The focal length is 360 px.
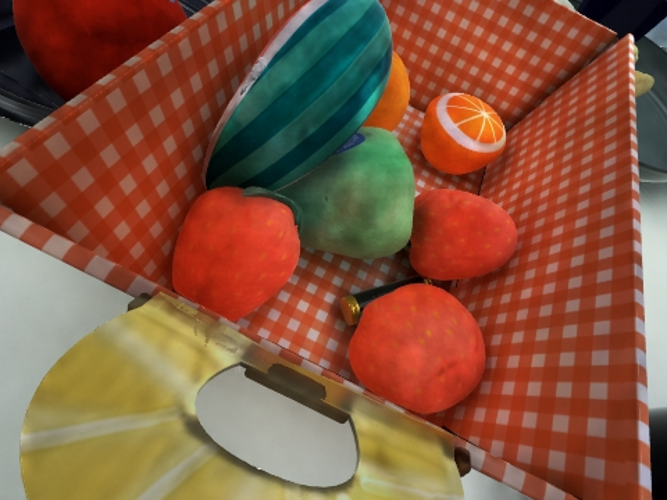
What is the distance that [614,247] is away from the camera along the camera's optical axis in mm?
128

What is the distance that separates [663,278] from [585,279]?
0.20 m

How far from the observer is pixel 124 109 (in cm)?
11.2

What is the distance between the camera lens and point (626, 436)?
0.300ft

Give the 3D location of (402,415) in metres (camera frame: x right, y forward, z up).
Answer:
(0.016, 0.082, -0.038)

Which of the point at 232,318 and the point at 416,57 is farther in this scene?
the point at 416,57

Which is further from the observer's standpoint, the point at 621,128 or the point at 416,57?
the point at 416,57

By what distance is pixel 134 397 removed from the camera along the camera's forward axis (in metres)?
0.07

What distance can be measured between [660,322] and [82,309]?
1.141 feet

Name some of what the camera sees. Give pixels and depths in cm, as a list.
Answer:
- orange toy citrus (455,138): 21.8 cm
- toy strawberry (403,354): 13.5 cm
- red toy fruit (470,227): 16.7 cm

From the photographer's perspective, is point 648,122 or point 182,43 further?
point 648,122

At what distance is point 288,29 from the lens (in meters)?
0.14

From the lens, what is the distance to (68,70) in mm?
175

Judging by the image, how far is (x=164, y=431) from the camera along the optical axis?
63 millimetres

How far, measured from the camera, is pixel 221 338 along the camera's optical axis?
0.08 metres

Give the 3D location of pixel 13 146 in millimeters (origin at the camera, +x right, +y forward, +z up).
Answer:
(-77, 91, 25)

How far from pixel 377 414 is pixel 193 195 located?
12.0cm
